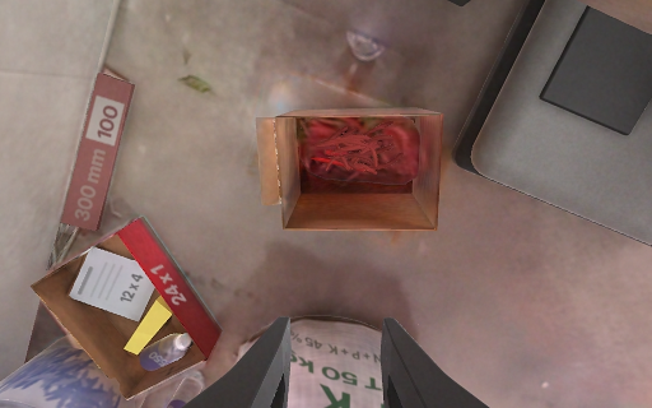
The range from the camera to the long red packet at x=103, y=138 is 85.1 centimetres.
The estimated depth of the yellow carton at x=162, y=309 from the camera is 85.9 centimetres.
In terms of distance to the camera, between the red chilies at x=380, y=154 and the white paper at x=111, y=278 the larger belongs to the white paper.
